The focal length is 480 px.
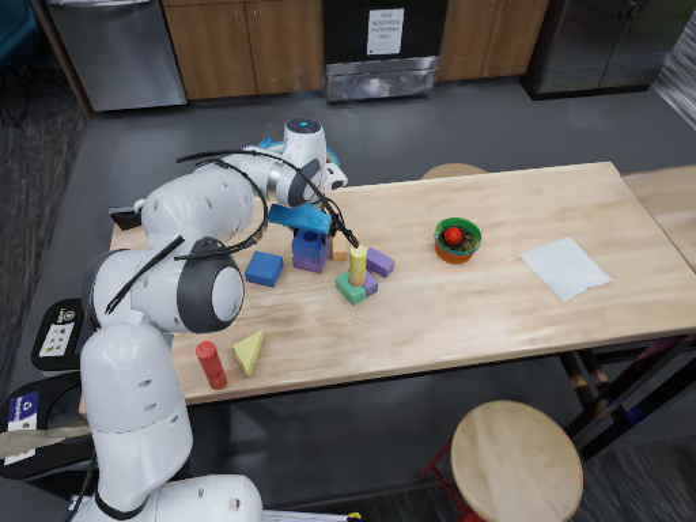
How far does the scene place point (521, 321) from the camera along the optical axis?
1.166 metres

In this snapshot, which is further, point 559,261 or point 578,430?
point 578,430

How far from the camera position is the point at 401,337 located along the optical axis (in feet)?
3.723

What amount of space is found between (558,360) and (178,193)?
2.040 m

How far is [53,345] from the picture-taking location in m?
1.620

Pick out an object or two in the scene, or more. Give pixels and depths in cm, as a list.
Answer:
- yellow triangular block (248, 358): 105.4 cm
- stool (532, 469): 125.0 cm
- white paper sheet (563, 256): 129.1 cm
- red cylinder (205, 351): 93.6 cm
- yellow cylinder (355, 257): 109.3 cm

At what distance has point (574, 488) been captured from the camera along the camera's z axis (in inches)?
48.16

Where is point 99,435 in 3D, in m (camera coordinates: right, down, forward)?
(-0.286, 0.201, 0.558)

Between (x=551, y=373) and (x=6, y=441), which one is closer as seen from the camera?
(x=6, y=441)

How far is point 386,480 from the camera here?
6.137ft

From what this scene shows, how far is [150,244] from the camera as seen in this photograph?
2.062 feet

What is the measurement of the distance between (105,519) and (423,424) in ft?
5.202

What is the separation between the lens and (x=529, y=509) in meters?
1.192

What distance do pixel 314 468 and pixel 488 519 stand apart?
2.875 ft

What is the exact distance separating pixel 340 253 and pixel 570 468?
2.669 feet

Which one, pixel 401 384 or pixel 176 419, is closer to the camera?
pixel 176 419

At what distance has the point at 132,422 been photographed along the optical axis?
550mm

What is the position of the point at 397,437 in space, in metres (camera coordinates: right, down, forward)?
(0.202, 0.718, 1.976)
